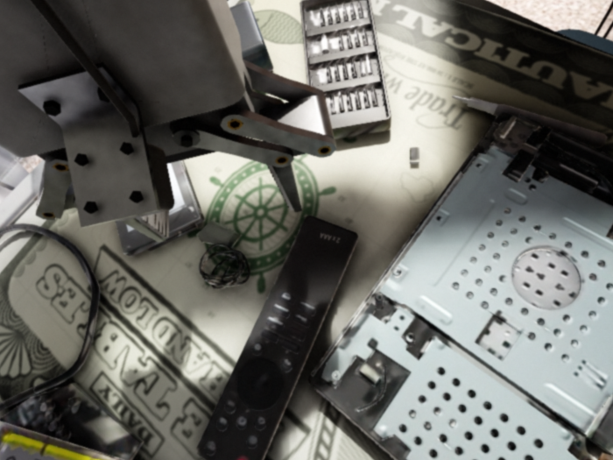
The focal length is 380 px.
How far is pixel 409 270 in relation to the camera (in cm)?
25.7

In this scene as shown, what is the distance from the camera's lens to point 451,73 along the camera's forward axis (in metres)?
0.317

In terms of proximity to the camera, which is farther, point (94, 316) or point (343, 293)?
point (94, 316)

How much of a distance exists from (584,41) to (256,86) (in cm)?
101.4

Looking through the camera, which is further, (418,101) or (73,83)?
(418,101)

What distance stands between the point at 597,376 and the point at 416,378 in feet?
0.330

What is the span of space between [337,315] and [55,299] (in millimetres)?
237

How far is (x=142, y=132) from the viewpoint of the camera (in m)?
0.124

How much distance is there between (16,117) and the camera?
0.412 feet

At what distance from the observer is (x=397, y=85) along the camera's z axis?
323mm

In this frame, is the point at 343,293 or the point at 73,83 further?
the point at 343,293

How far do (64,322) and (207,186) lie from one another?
16.0cm

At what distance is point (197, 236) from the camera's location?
312 mm

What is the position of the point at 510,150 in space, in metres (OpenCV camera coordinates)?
(0.143, -0.056, 0.266)

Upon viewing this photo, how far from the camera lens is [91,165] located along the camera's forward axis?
0.126 meters

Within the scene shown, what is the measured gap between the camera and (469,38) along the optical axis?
324 millimetres

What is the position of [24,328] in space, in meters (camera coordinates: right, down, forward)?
(-0.233, 0.081, 0.319)
